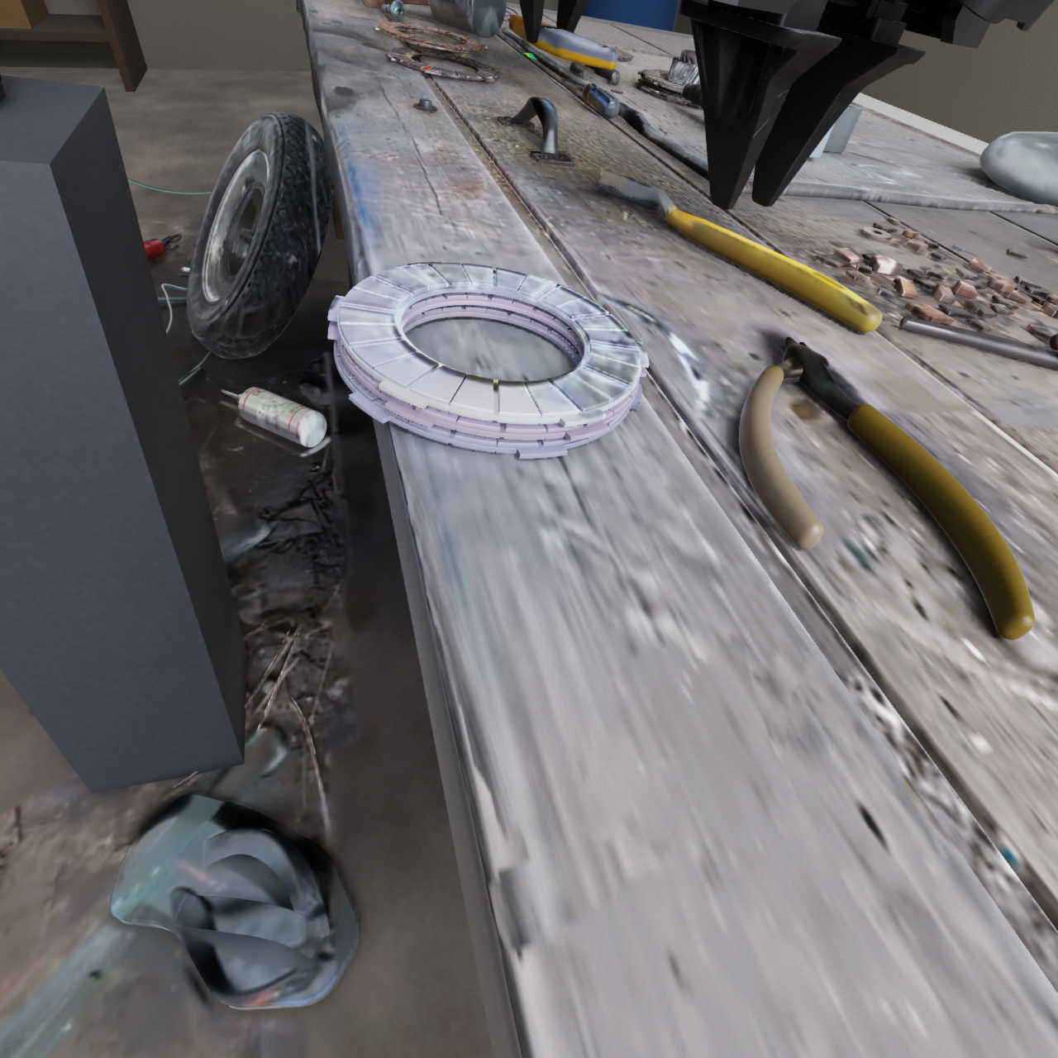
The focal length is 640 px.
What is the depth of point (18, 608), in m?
0.444
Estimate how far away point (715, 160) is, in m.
0.286
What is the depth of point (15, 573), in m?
0.422
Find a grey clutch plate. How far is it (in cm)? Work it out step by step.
Pixel: (485, 75)
Edges: (387, 53), (499, 76)
Size in the image = √((499 - 387)² + (76 - 53)²) = 114 px
Real size ≈ 9.4 cm
Distance = focal length × real size / size in the image = 640 × 9.4 / 114 = 52.8 cm
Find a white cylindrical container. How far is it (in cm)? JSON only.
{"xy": [253, 400], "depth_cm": 102.2}
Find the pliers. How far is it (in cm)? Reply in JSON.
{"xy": [758, 450], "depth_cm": 18.2}
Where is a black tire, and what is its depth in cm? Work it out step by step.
Pixel: (275, 250)
Edges: (221, 357), (301, 117)
Size in the image = √((301 - 221)² + (357 - 117)²) = 253 px
Real size ≈ 40.6 cm
Distance = focal length × real size / size in the image = 640 × 40.6 / 253 = 102.7 cm
